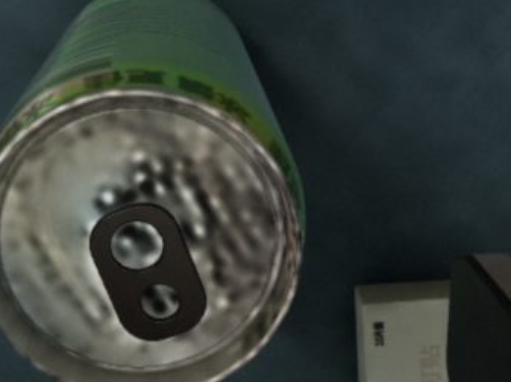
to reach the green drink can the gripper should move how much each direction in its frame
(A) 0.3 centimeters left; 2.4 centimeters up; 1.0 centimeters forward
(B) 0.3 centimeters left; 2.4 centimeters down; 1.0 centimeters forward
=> A
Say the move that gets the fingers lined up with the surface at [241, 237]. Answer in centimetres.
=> 1.3 centimeters right; 0.7 centimeters up
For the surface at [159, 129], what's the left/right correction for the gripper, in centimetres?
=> 0.1 centimeters left
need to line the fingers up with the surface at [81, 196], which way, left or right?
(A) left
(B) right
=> A
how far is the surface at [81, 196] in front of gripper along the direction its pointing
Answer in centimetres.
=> 1.0 centimeters
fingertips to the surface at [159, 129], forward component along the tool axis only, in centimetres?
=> 0.9 centimeters
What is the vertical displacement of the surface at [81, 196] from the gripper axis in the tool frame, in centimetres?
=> 1.4 centimeters up
